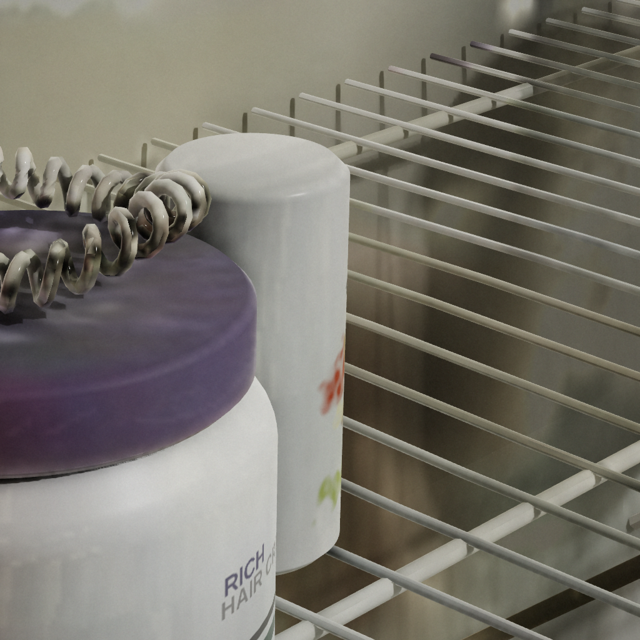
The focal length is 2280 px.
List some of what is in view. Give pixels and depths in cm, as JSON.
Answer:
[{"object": "coiled hair tie", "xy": [154, 212], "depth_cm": 42.6}]

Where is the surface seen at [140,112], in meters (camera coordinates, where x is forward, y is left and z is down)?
(0.806, 0.064, -0.074)

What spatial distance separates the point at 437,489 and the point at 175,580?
0.596m

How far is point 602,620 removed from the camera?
115.8 centimetres

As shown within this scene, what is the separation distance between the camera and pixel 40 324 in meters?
0.427

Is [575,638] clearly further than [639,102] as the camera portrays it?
Yes

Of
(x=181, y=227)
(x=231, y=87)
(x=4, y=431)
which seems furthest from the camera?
(x=231, y=87)

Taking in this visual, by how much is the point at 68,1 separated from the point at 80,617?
389 millimetres

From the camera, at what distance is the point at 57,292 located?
1.449ft

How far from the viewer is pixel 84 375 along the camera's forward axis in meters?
0.406

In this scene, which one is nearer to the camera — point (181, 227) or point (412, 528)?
point (181, 227)

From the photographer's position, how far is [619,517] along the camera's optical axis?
3.746 feet

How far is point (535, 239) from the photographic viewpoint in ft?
3.335

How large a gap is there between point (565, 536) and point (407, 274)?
0.216 meters

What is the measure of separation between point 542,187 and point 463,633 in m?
0.214

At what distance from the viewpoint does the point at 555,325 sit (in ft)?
3.439

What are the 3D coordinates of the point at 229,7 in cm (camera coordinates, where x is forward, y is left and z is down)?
(82.6, 3.3, -11.3)

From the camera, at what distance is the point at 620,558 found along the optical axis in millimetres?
1154
